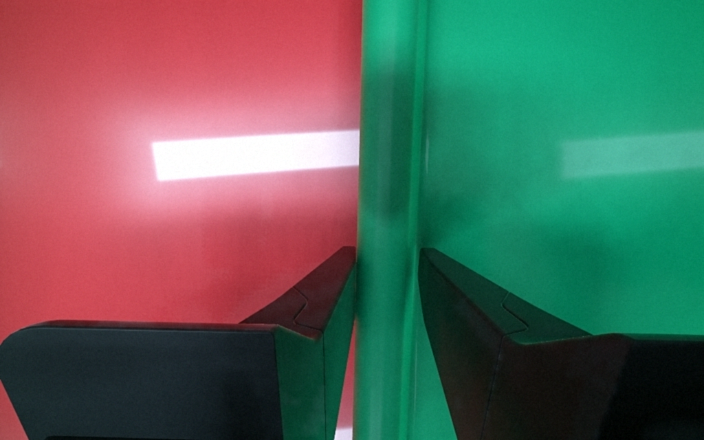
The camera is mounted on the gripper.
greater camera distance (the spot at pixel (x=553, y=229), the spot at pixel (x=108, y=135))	The spot at pixel (x=108, y=135)
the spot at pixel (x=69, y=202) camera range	147 millimetres
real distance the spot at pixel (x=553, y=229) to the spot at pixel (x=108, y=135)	170 millimetres
